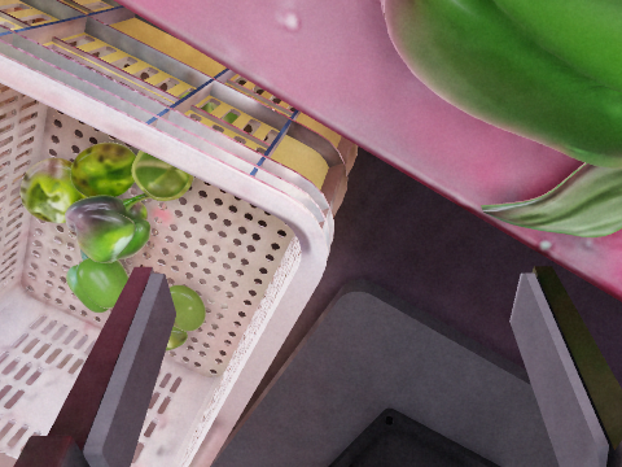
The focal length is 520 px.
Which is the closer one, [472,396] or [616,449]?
[616,449]

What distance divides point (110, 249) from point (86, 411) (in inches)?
22.07

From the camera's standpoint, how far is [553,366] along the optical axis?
9.8 cm

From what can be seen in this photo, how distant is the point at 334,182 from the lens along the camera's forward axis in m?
0.36

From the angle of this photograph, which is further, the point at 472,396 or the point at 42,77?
the point at 472,396

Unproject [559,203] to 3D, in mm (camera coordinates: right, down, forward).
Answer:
(88, -11, 181)

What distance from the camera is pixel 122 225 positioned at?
604 millimetres

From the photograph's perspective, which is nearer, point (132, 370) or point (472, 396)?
point (132, 370)

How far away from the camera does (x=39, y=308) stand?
0.77 m

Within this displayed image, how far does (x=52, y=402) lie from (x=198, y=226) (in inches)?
11.42

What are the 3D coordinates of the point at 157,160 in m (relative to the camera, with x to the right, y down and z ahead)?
(-0.178, -0.085, 0.613)

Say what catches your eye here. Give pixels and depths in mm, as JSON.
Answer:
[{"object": "green bell pepper", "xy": [87, 221], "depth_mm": 593}]

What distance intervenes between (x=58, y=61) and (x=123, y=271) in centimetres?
41.4

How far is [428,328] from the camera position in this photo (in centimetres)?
62.4

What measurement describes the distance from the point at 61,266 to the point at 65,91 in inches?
20.04

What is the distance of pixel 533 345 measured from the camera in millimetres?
109

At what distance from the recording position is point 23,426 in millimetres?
645

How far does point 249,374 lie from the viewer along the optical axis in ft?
1.21
